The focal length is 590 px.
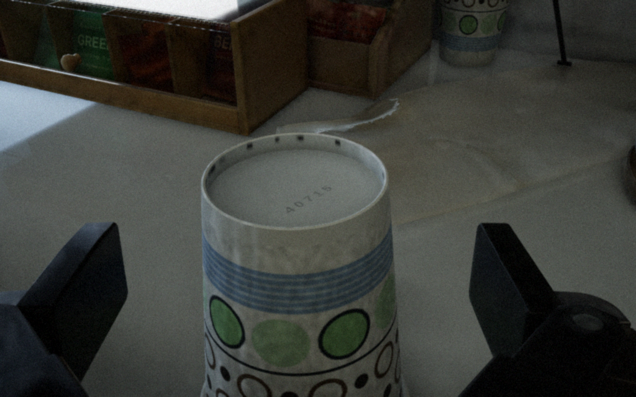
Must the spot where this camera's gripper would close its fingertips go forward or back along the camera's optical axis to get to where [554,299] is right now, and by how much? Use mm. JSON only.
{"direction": "back", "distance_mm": 47}

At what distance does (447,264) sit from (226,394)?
184mm

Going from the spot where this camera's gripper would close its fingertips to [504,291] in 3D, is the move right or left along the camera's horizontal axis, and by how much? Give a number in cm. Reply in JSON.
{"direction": "right", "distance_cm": 4.3}

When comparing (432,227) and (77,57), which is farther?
(77,57)

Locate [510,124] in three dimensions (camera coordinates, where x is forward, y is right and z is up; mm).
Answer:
(498, 163, 63)

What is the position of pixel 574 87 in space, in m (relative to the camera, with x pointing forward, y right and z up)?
(0.562, 0.244, 0.106)

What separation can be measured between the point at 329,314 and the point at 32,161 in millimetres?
372

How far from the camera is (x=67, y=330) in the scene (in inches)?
4.41

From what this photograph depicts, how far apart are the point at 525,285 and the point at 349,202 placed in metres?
0.083

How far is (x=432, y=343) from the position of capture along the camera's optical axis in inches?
11.85

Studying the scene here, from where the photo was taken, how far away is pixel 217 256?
0.183 meters

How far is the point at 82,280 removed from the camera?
119 mm

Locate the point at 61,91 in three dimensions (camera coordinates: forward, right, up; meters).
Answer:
(0.574, -0.249, 0.104)

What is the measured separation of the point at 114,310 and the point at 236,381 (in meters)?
0.076

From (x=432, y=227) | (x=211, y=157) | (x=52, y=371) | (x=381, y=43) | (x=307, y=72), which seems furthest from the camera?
(x=307, y=72)

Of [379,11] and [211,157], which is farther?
[379,11]

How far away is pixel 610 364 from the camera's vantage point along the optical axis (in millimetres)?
91

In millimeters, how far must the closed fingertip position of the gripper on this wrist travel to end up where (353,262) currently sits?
29

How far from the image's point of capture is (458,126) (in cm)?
49.7

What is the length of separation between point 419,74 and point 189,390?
0.427m

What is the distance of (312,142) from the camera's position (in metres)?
0.217

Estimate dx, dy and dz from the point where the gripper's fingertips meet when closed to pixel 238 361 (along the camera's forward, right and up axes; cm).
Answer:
(4.1, -2.1, -4.6)

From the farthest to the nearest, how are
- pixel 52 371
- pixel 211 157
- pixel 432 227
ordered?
pixel 211 157 → pixel 432 227 → pixel 52 371

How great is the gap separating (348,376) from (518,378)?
0.124 metres

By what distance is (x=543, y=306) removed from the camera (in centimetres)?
10.6

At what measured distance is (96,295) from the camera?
0.127m

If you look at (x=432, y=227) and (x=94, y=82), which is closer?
(x=432, y=227)
